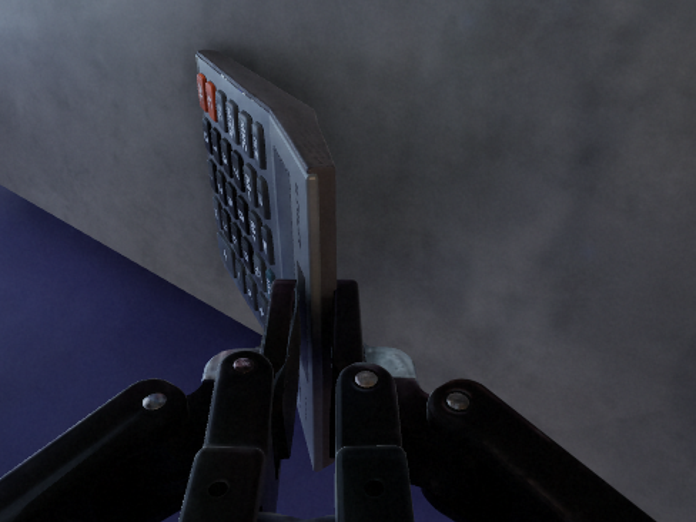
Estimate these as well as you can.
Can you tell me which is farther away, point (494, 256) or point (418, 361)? point (418, 361)
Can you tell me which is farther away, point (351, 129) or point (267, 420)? point (351, 129)
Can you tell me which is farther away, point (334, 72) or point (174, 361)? point (174, 361)
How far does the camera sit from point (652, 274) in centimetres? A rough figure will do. 20 centimeters
